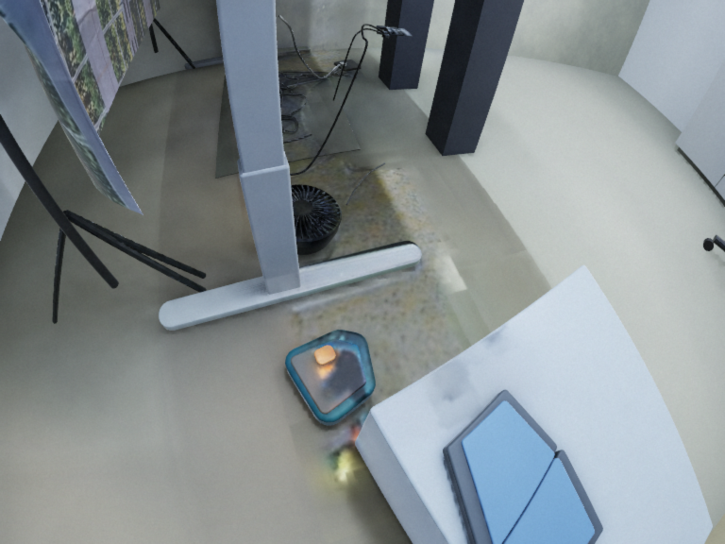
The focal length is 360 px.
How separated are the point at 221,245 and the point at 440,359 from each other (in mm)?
632

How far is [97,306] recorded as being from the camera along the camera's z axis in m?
0.783

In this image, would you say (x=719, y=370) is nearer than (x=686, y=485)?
No

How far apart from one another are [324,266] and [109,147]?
108.0 cm

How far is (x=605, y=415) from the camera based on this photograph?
1.375ft

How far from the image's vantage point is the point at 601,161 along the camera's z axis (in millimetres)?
1365

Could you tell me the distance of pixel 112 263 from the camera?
86.2 cm

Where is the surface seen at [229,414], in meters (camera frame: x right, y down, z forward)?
(-0.277, 0.296, 0.685)

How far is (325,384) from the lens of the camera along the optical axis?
0.687 m

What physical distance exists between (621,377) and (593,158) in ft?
4.288

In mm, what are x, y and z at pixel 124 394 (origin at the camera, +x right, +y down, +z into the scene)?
(-543, 278, 671)

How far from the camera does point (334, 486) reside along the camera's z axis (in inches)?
24.51

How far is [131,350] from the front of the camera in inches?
28.82

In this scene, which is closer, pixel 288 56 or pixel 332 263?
pixel 332 263

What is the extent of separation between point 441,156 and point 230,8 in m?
1.002

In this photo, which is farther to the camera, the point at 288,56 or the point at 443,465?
the point at 288,56

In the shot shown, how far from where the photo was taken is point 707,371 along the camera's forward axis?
0.796 metres
